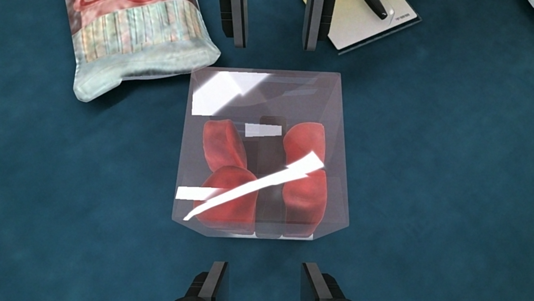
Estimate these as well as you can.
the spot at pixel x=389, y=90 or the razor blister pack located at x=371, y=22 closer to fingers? spot at pixel x=389, y=90
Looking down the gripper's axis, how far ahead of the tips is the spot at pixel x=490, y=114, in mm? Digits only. 135
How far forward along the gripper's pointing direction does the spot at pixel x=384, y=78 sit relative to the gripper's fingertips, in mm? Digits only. 147
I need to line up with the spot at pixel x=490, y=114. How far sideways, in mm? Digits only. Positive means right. 204
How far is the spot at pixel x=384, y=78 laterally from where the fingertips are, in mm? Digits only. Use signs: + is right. 112
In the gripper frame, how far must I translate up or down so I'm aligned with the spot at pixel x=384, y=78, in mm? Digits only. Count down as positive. -128
